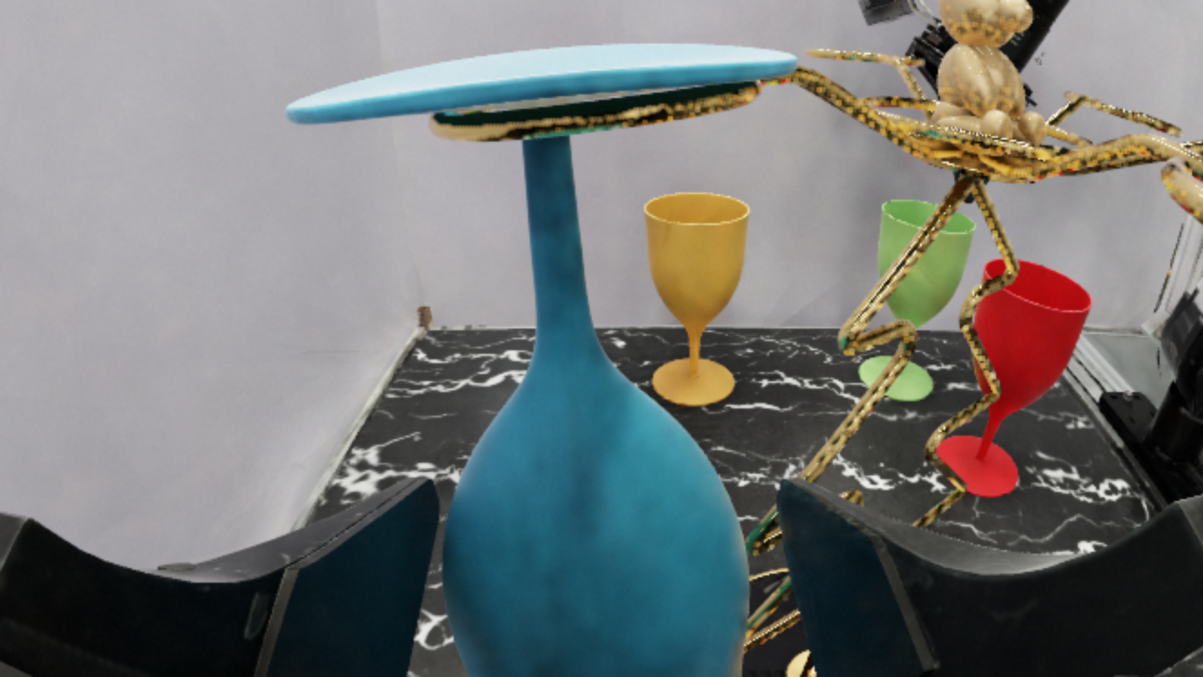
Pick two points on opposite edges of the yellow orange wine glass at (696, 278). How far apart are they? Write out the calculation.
True size ≈ 18.5 cm
Edges: (696, 192), (696, 406)
Size in the image = 406 − 192 = 214 px
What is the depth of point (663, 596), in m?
0.11
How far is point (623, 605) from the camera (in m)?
0.11
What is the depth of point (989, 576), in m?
0.07
